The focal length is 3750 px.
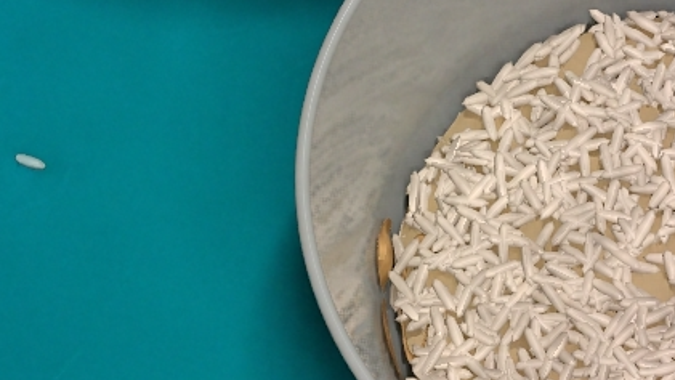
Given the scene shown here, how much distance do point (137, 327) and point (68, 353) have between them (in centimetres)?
1.1

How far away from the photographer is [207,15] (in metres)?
0.604

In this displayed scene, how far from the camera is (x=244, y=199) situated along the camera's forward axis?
23.22 inches

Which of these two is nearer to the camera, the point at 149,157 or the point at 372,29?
the point at 372,29

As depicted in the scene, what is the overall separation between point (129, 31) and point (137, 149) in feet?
0.070

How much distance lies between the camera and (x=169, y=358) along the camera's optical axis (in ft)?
1.899

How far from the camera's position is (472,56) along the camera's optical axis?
583mm

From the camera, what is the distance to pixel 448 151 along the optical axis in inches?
22.78

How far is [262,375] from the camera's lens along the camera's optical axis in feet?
1.894

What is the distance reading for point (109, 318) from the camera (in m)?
0.582

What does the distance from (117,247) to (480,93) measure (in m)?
0.062

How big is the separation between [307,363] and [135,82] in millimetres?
56

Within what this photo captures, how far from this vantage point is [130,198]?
59.0 centimetres

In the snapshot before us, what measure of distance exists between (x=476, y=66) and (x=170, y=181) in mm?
52

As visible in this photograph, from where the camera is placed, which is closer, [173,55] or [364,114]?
[364,114]

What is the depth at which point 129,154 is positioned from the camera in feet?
1.947

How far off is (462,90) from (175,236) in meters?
0.050

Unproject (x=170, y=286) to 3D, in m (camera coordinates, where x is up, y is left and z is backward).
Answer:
(-0.015, 0.026, -0.584)

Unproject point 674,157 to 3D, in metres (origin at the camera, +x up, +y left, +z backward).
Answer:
(0.005, -0.052, -0.576)

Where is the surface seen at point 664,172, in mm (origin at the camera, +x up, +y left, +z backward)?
(3, -50, -575)
